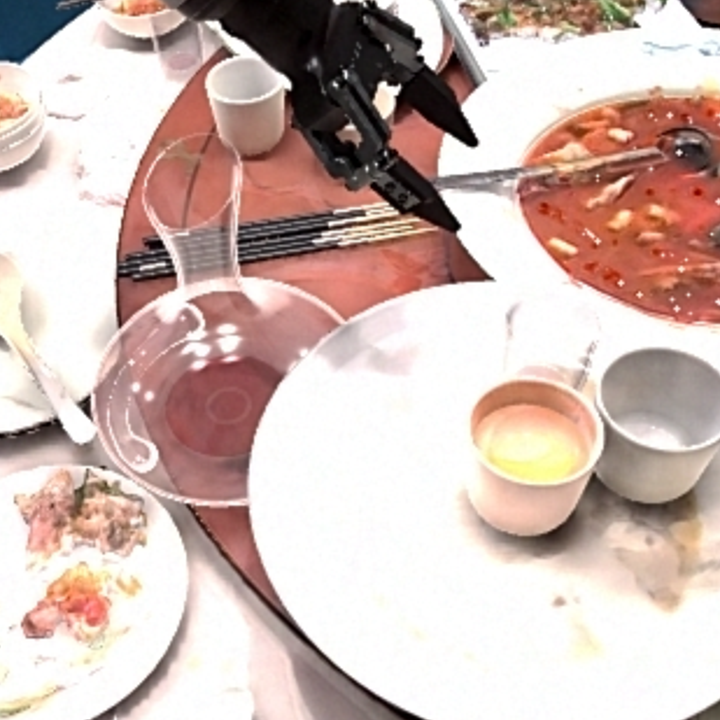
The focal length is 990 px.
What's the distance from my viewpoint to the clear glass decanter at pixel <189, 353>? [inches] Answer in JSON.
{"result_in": 25.5}
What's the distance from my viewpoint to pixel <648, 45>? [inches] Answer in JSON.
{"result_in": 35.6}
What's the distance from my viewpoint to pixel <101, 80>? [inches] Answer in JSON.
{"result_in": 43.5}
